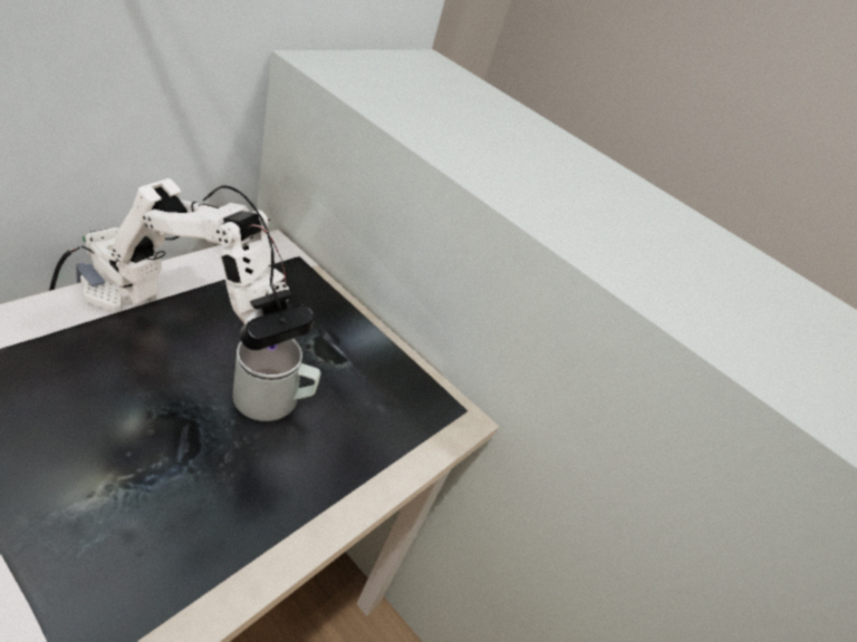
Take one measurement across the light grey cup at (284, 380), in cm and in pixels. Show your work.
Physical span ≈ 11.5 cm
Edges: (234, 380), (318, 380)
Span in the image = 318 - 234 = 84 px
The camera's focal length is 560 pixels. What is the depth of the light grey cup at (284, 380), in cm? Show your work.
Distance = focal length * physical span / span in the image = 560 * 11.5 / 84 = 76.7 cm
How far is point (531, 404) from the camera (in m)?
0.86
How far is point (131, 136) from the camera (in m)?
0.90
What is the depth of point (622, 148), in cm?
218.9
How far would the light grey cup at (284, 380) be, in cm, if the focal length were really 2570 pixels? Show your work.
Distance = focal length * physical span / span in the image = 2570 * 11.5 / 84 = 351.8 cm
